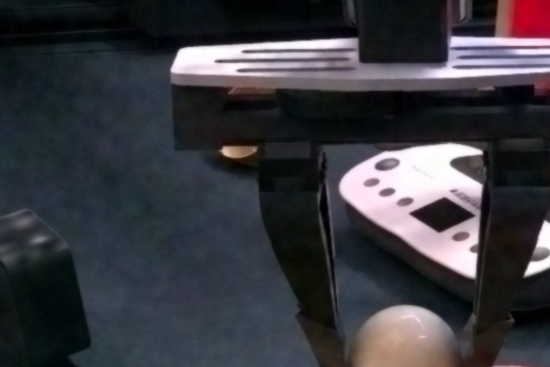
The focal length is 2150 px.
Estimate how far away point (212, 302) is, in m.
0.907
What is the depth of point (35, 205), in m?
1.003
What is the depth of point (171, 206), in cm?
101.7
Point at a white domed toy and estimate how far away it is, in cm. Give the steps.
Pixel: (383, 351)
Opposite edges: (353, 341), (458, 341)
Span in pixels = 458 - 353 = 105 px
Actual span ≈ 3.6 cm
Distance = focal length · actual span / span in pixels = 2150 · 3.6 / 105 = 73.7 cm
